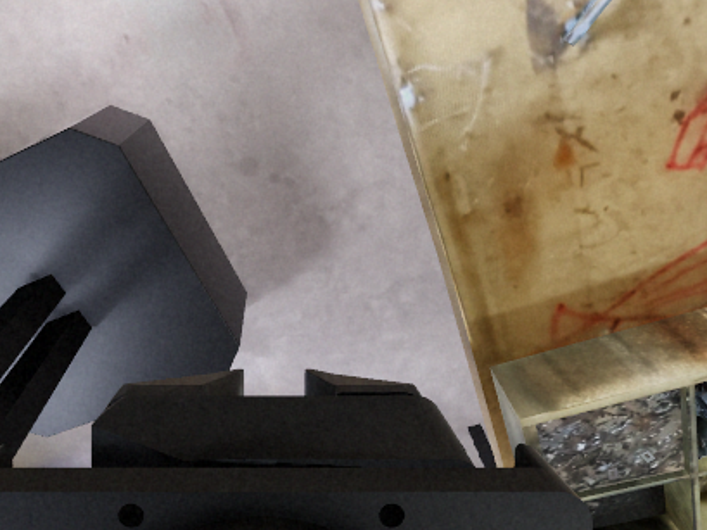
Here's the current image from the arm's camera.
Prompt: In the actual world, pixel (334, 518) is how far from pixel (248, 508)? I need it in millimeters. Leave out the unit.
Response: 13

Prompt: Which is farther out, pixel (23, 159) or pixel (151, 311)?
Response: pixel (151, 311)

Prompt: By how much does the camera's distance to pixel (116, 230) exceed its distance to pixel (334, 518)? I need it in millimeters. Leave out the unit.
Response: 752

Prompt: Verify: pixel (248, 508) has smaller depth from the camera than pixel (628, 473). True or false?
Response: True

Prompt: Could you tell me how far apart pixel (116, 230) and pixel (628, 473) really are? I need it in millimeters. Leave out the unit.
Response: 816

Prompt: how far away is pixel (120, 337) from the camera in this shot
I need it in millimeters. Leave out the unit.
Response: 948

